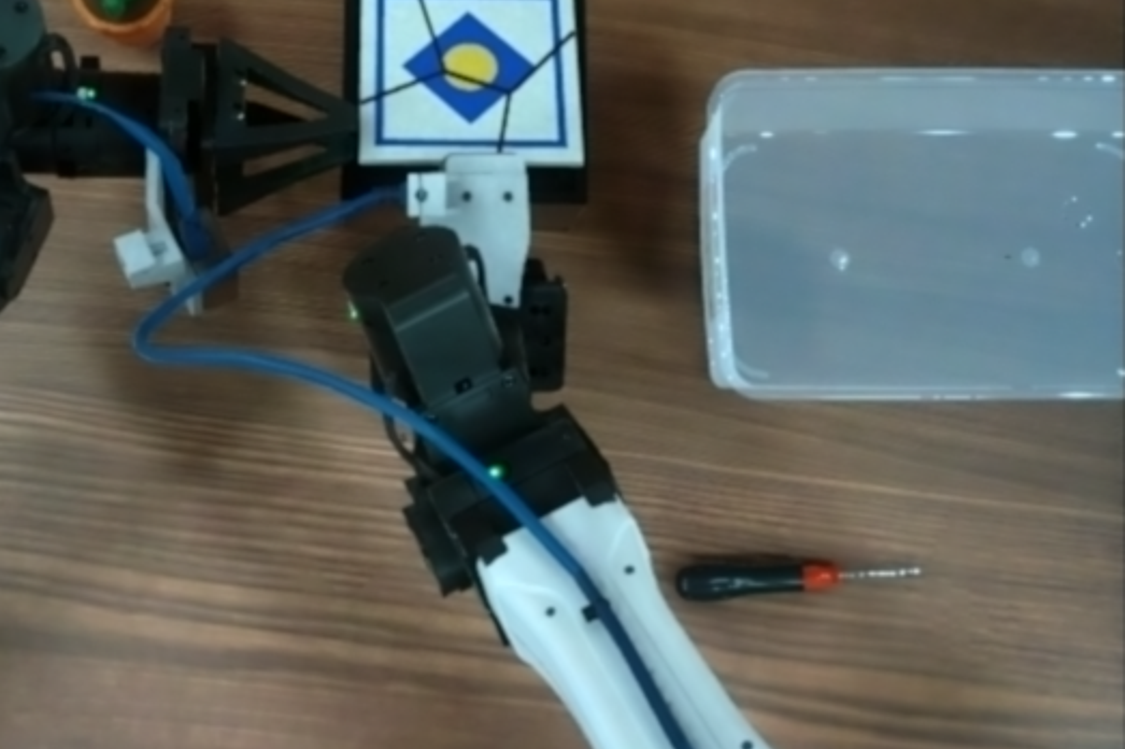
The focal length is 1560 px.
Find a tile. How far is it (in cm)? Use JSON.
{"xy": [519, 80], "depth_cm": 86.2}
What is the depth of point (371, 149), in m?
0.837
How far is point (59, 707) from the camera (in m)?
0.896
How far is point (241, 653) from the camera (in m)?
0.905
